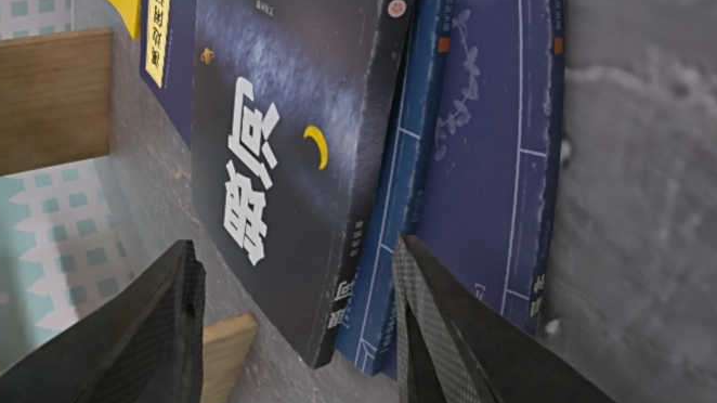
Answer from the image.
**Question:** Fingertips to the dark blue book @ (496, 122): how far, in millimetres?
**Answer:** 76 mm

**Question:** Find which of the book @ (283, 76) and the point at (181, 108) is closer to the robot's fingertips.
**Answer:** The book @ (283, 76)

